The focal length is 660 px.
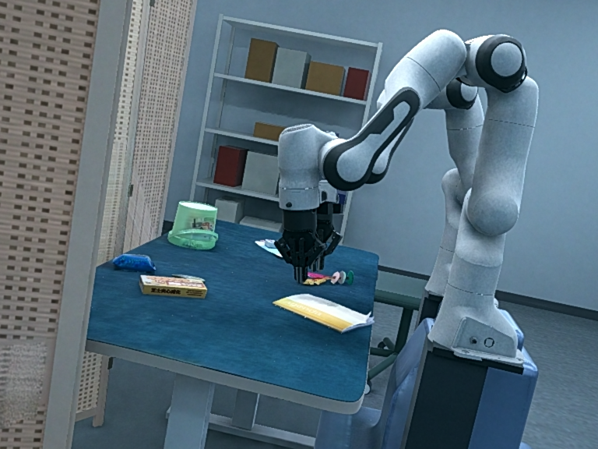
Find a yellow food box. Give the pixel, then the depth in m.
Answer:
(189, 288), 1.572 m

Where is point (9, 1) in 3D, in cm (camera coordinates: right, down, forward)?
(-43.6, -33.5, 100.2)

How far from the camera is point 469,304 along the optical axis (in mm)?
1512

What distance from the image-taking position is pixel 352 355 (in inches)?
54.88

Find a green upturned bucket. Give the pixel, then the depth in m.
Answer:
(195, 233), 2.053 m

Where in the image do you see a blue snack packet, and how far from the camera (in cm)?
(122,259), 168.3 cm

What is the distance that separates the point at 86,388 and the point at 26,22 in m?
1.58

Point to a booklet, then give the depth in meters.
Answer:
(312, 309), 1.621 meters

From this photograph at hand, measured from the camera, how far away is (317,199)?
1.45 meters

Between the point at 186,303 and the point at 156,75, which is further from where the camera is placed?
the point at 156,75

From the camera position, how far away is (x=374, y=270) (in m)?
2.23

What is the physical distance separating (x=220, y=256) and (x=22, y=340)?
0.94 metres

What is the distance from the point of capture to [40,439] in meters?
1.16

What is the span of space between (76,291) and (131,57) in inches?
47.11

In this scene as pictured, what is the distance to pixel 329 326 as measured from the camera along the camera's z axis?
1.55m

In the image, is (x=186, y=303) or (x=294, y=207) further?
(x=186, y=303)

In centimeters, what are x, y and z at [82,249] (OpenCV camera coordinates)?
(-35.8, 4.1, 110.1)

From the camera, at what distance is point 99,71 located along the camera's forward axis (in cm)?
104.8

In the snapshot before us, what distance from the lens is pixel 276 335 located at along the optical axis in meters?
1.43

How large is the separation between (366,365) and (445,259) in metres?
0.75

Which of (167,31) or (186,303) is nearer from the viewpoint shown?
(186,303)
